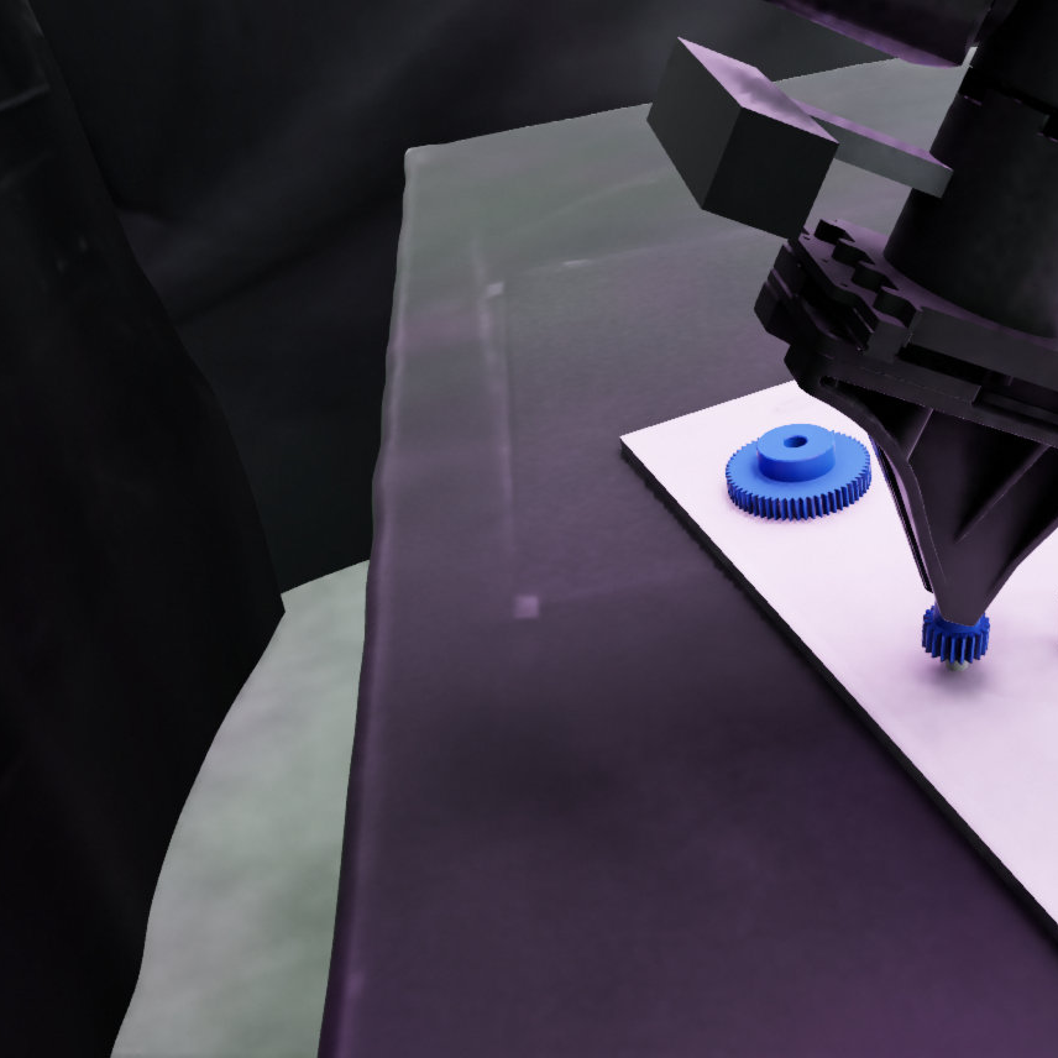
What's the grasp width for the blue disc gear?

2.4 in

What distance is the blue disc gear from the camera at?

21.0 in

